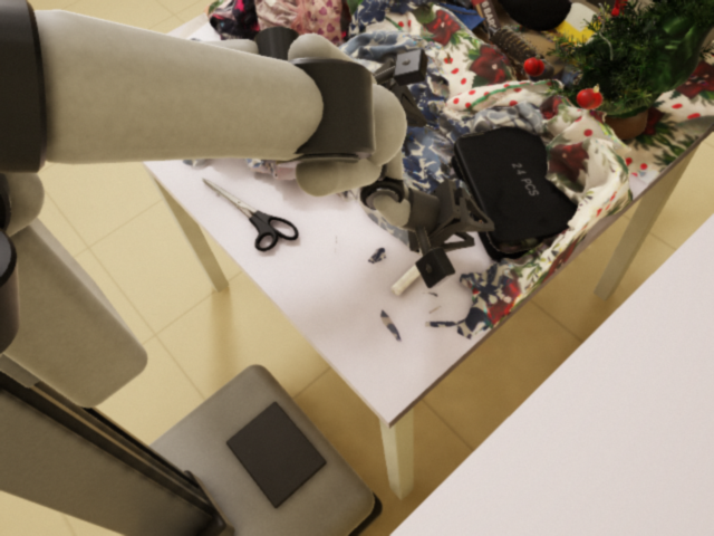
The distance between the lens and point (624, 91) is 890 millimetres.
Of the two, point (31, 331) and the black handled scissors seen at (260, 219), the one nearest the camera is point (31, 331).
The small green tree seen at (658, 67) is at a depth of 849 millimetres.
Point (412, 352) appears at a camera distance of 833 millimetres.
